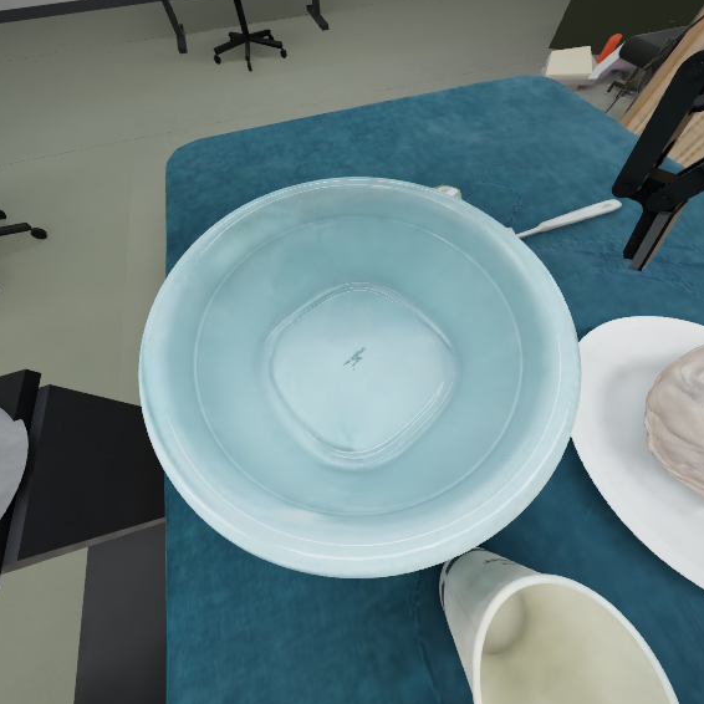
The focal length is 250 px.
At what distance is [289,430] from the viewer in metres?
0.215

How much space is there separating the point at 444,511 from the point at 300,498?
0.077 metres

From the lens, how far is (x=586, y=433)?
194mm

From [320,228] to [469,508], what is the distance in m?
0.228

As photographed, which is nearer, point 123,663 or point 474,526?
point 474,526

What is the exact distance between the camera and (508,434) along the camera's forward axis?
0.144 m

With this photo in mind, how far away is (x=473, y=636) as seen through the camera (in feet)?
0.374

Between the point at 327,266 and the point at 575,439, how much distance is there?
0.837 feet

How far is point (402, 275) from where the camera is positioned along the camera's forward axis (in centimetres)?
25.2

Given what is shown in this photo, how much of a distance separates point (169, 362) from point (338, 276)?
174 millimetres

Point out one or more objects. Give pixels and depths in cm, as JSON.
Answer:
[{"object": "white toothbrush", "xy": [593, 208], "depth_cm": 30.2}, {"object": "blue basin", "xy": [372, 320], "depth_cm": 25.4}]

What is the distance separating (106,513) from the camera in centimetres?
26.6

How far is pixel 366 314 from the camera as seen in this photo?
0.257 meters

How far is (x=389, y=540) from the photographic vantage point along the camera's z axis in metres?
0.110

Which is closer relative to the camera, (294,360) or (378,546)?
(378,546)

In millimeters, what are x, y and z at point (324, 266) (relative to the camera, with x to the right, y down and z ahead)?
(-28, -90, 254)

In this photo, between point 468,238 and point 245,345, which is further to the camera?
point 245,345

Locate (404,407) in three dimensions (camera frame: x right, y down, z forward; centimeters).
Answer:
(4.7, 4.6, 22.1)
